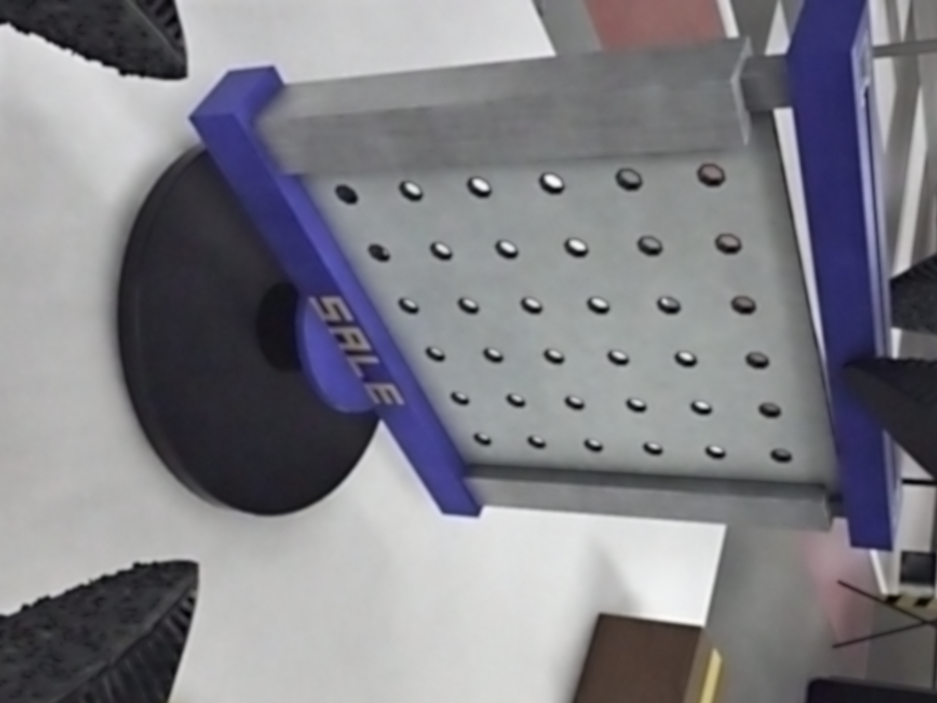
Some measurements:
In the end effector's own frame, reaching the post located at 679,505 takes a move of 84 millimeters right, 67 millimeters down and 227 millimeters forward.
The forward offset of the rail located at 840,56 from the gripper's fingertips along the approach axis is 71 millimeters.
The sideways and vertical offset from the gripper's axis to the rail located at 840,56 is 123 millimeters right and 64 millimeters up.
The in-plane displacement between the gripper axis and the panel located at 681,212 amounts to 85 millimeters right and 35 millimeters up.
The lateral shift required before the jaws line up with point 36,507 is 116 millimeters left.
Right now, point 591,445 is 240 millimeters from the gripper tips.
The panel located at 681,212 lies ahead of the gripper tips, along the gripper axis, by 131 millimeters.
